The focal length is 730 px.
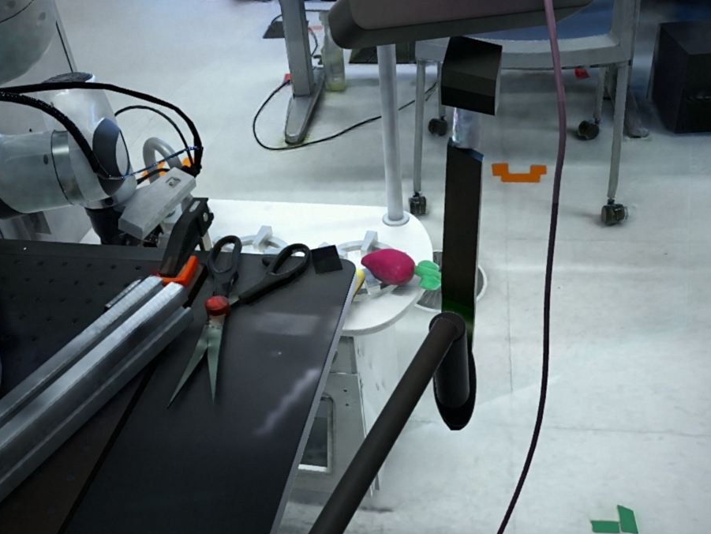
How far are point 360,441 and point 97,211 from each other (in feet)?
1.710

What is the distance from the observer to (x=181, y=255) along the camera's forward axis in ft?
2.218

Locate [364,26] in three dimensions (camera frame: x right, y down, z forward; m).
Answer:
(0.005, -0.138, 0.421)

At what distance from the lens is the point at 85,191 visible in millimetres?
896

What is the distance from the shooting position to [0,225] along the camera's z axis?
3.359 ft

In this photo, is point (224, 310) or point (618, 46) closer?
point (224, 310)

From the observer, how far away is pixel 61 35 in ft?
3.717

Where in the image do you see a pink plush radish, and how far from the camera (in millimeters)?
(380, 268), 1011 millimeters

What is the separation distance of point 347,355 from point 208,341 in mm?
448

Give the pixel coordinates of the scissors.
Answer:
(213, 332)

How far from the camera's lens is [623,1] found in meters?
1.627

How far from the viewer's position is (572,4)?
47.1 centimetres

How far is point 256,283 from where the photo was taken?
0.668m

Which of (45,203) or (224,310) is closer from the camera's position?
(224,310)

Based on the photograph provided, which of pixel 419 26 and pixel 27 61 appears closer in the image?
pixel 419 26

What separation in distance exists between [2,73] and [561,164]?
56.4 centimetres

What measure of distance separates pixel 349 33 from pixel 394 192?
71.7 centimetres

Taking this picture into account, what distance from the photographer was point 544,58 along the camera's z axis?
5.560 ft

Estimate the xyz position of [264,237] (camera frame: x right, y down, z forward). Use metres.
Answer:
(-0.141, -0.046, 1.143)
